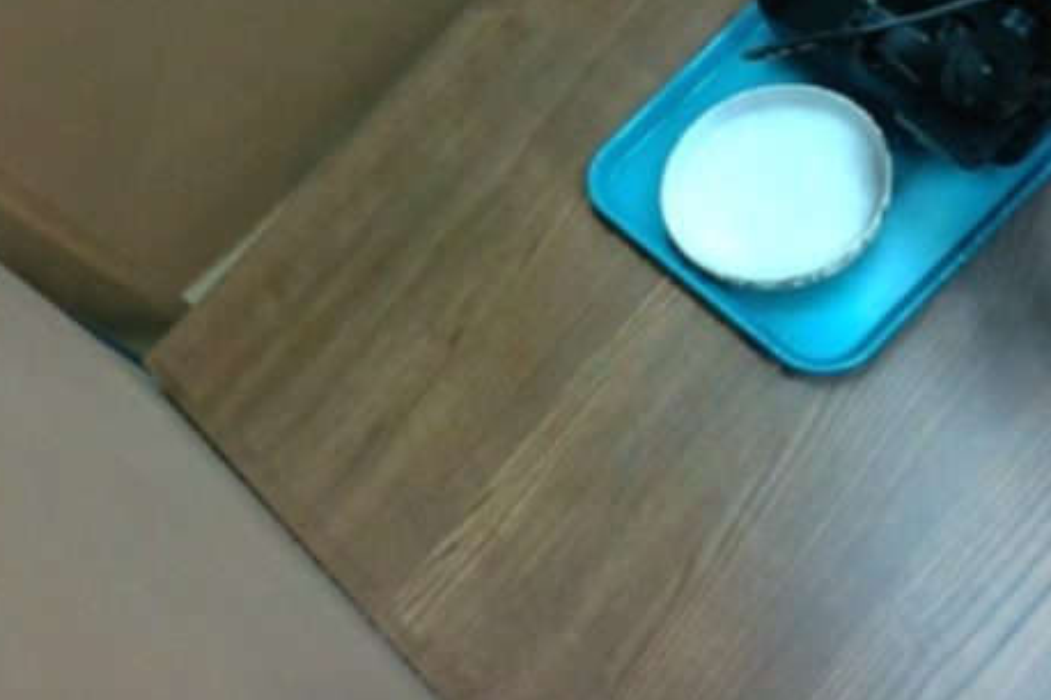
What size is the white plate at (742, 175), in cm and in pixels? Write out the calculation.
Real size ≈ 18.2 cm
Edges: (663, 183), (889, 183)
Size in the image = 889 - 663 = 226 px
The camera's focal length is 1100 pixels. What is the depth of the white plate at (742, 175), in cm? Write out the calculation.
Distance from the camera = focal length × real size / size in the image = 1100 × 18.2 / 226 = 88.6 cm
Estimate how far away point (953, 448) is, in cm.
79.5
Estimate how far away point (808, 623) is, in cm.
77.3
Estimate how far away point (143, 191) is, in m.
1.081
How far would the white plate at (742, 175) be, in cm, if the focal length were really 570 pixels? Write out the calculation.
Distance from the camera = focal length × real size / size in the image = 570 × 18.2 / 226 = 45.9 cm
